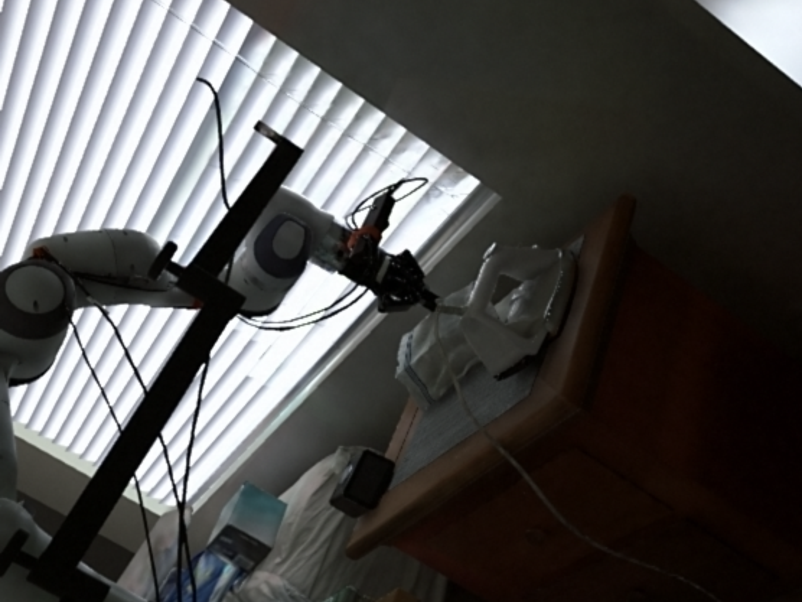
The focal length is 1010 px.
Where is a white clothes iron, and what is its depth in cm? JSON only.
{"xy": [532, 312], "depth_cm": 143.7}
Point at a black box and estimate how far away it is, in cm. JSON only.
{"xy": [367, 481], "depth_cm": 173.4}
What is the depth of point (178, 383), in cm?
78.2
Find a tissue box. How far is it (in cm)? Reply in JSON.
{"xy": [257, 508], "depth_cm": 214.1}
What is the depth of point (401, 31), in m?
1.54
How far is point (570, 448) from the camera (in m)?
1.41
